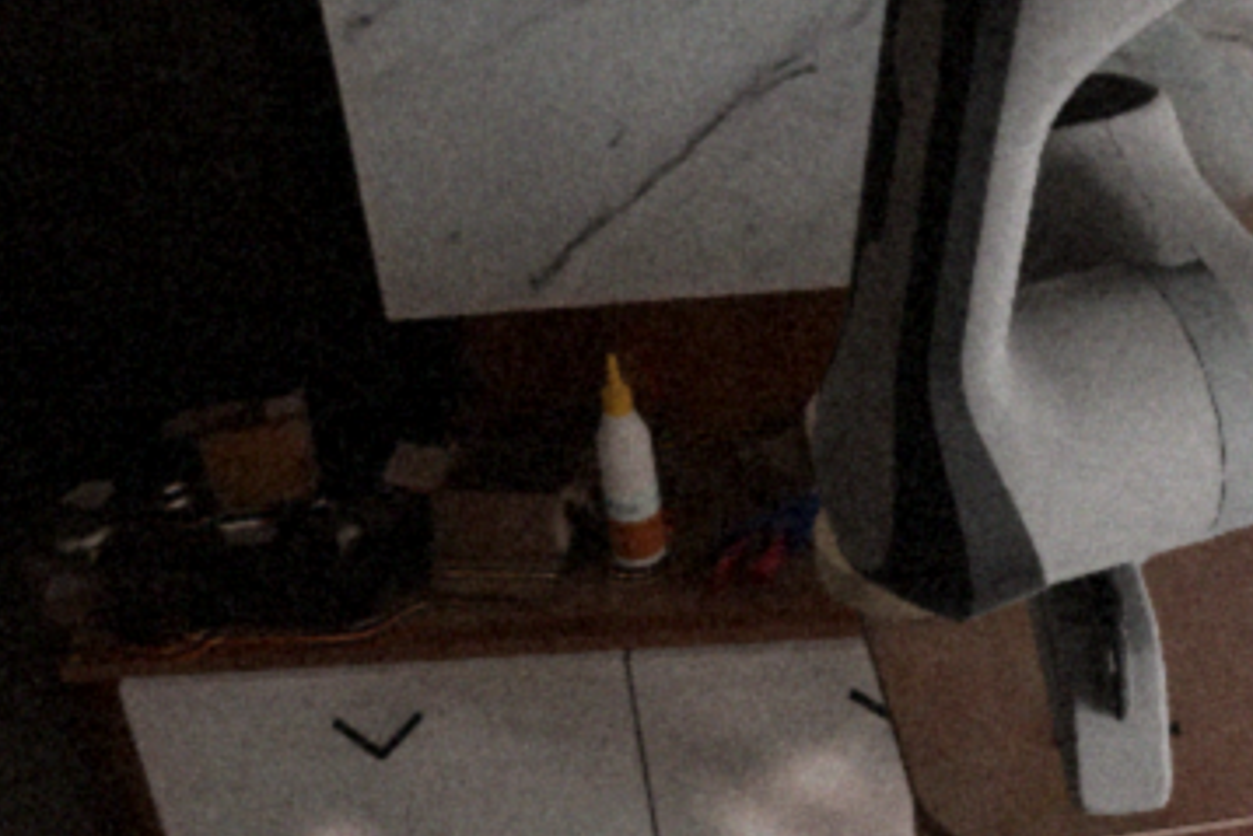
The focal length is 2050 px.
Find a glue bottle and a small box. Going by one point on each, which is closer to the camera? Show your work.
Glue bottle: at (621, 452), depth ≈ 202.9 cm
Small box: at (271, 449), depth ≈ 224.9 cm
Depths: 202.9 < 224.9
Closer: glue bottle
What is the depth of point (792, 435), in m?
2.230
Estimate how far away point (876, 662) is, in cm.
97.5
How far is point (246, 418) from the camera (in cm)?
225.6
